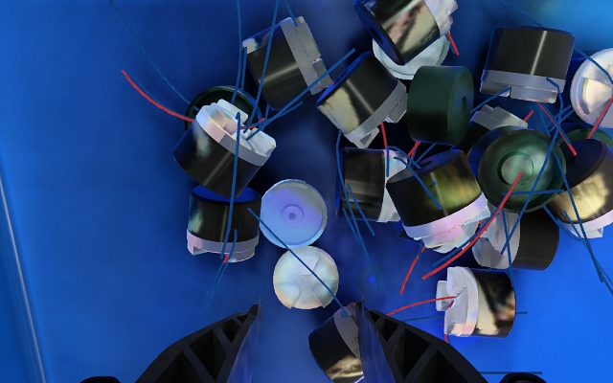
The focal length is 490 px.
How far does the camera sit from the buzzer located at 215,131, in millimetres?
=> Roughly 111 millimetres
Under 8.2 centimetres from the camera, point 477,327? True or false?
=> False
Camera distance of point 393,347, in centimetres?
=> Roughly 10.6 centimetres
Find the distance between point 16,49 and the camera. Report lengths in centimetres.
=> Roughly 13.5 centimetres
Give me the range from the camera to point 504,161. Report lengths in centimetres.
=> Roughly 11.5 centimetres
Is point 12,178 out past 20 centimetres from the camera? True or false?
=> False
